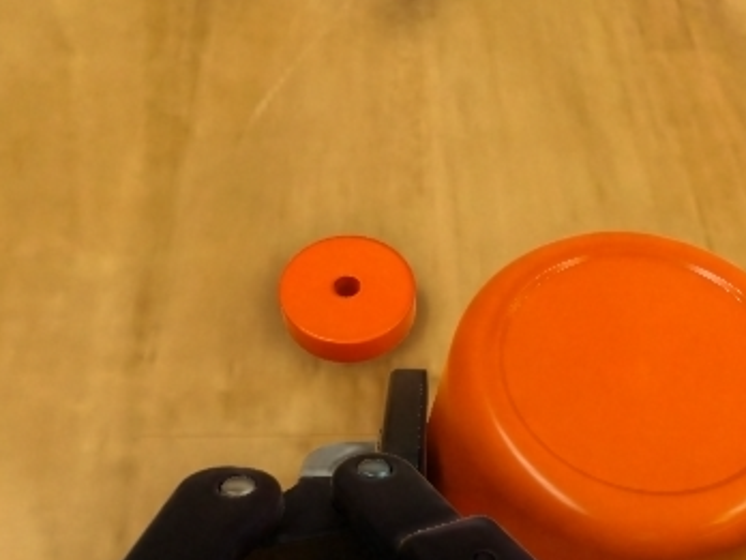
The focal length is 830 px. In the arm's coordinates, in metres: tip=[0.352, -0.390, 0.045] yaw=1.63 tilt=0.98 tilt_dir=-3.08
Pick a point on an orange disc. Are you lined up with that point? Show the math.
Orange disc: pixel (363, 277)
Spot straight below the gripper: (571, 435)
Error right in the image ~ -0.050 m
Error up in the image ~ 0.057 m
Image right, in the arm's axes = (cos(yaw), sin(yaw)) = (cos(1.63), sin(1.63)) = (-0.059, 0.998)
Image up, in the arm's axes = (-sin(yaw), cos(yaw)) = (-0.998, -0.059)
Move = error right * image right + error up * image up = -0.050 * (-0.059, 0.998) + 0.057 * (-0.998, -0.059) = (-0.054, -0.053) m
Target = tip + move = (0.352, -0.390) + (-0.054, -0.053) = (0.298, -0.443) m
Distance to move = sqrt((-0.054)**2 + (-0.053)**2) = 0.076 m
Lined up (within 0.02 m)? 0.076 >= 0.02, so no
